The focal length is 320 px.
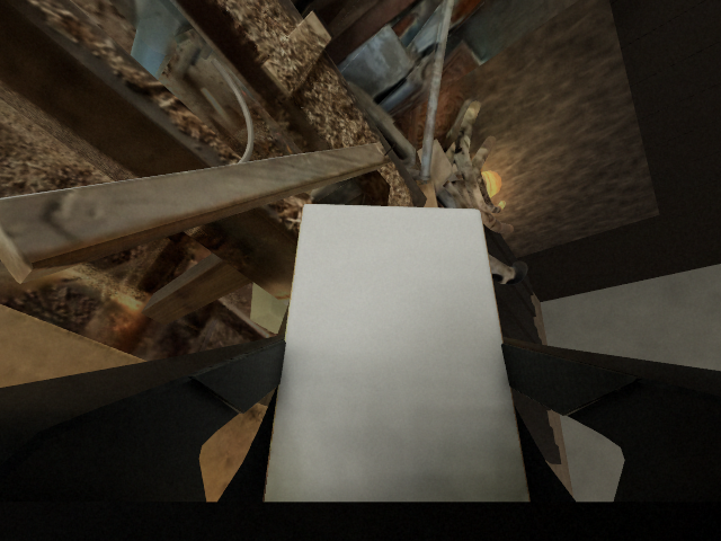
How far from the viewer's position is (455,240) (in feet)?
0.273

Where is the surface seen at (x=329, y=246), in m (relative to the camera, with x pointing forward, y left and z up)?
(0.084, 0.008, 0.006)

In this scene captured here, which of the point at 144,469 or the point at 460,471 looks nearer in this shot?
the point at 144,469

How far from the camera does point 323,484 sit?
0.060 m

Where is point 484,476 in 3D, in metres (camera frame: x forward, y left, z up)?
(0.060, -0.024, -0.039)

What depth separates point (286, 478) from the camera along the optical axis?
0.200 feet

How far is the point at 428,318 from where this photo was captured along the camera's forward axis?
2.91 inches

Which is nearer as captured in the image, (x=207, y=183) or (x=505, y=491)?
(x=505, y=491)

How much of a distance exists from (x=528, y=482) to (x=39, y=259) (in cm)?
16.7

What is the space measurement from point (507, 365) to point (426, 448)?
0.024 metres

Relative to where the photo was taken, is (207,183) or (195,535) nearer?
(195,535)

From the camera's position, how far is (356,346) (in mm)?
72

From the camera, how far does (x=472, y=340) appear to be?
0.234 ft

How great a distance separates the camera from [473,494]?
5.9cm

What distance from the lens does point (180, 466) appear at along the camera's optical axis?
3.8 centimetres

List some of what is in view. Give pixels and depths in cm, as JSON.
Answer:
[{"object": "wooden board", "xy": [108, 221], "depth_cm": 14.0}]

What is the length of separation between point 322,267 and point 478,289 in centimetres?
3.9

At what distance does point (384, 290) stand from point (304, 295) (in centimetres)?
1.9
